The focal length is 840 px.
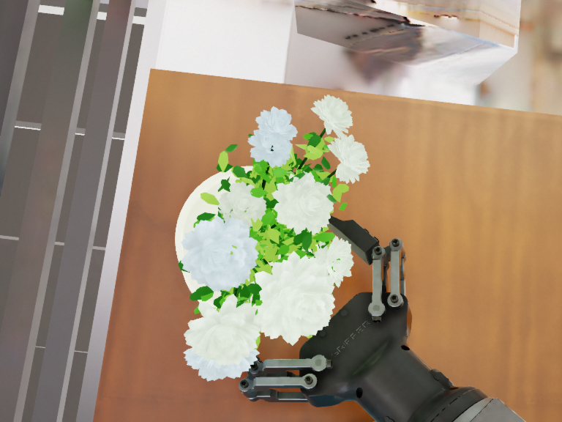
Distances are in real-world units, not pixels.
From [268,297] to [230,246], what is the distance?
0.132 feet

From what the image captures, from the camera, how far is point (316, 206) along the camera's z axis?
52.5 cm

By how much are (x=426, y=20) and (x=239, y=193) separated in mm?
1073

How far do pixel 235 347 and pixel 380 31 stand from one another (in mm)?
986

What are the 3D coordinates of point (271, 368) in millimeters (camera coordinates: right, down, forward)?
(-6, 103, 550)

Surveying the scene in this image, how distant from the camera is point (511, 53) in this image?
1.328 meters

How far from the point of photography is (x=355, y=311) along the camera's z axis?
0.561 metres

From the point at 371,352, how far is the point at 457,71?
1014 millimetres

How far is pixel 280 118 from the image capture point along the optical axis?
526 mm

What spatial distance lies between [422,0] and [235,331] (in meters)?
1.156

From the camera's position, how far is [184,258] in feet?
1.717

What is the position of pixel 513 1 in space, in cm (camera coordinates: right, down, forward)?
(37.4, -33.7, 135.6)

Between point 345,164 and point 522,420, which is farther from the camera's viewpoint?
point 345,164

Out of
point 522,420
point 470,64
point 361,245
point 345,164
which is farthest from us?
point 470,64

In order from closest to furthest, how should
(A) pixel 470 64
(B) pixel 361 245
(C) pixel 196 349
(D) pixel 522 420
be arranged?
(D) pixel 522 420 → (C) pixel 196 349 → (B) pixel 361 245 → (A) pixel 470 64

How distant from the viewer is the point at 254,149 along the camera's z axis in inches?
21.39

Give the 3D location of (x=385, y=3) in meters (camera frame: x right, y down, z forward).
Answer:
(0.190, -0.377, 1.531)

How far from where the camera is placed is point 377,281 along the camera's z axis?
561 millimetres

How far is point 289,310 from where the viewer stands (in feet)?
1.636

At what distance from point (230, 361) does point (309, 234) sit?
94 mm

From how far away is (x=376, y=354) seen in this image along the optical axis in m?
0.538

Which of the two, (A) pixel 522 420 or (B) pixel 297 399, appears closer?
(A) pixel 522 420

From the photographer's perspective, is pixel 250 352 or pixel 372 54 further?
pixel 372 54
